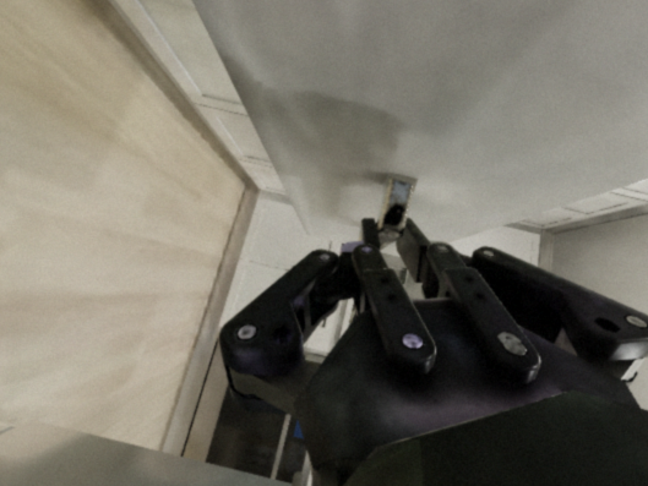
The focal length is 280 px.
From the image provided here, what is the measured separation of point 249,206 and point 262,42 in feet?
6.763

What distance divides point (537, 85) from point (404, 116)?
0.039 m

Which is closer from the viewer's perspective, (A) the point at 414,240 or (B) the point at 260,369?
(B) the point at 260,369

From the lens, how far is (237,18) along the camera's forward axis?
0.242 feet

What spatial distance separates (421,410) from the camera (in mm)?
64

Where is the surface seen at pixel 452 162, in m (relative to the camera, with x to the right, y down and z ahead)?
(0.057, -0.036, 0.117)

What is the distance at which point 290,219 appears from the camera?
1950 millimetres

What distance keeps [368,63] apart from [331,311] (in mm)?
96

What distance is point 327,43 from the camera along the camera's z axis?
7.3 cm

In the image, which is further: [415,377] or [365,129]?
[365,129]

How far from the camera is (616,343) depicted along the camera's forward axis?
0.075 m

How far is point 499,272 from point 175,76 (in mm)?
1068

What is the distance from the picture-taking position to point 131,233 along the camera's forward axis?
1.092 meters

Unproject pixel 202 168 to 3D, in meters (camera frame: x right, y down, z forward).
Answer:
(-0.611, -0.389, 1.440)

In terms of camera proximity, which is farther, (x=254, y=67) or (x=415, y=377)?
(x=254, y=67)

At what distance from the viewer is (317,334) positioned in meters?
1.835

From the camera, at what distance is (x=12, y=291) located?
2.484ft

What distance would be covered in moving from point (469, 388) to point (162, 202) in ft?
4.476

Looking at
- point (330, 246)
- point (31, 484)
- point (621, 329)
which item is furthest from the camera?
point (330, 246)

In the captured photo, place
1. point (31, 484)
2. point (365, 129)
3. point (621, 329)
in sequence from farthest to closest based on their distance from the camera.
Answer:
1. point (31, 484)
2. point (365, 129)
3. point (621, 329)

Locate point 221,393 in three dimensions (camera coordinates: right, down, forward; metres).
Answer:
(-0.614, 0.907, 1.797)

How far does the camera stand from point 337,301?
0.128 m
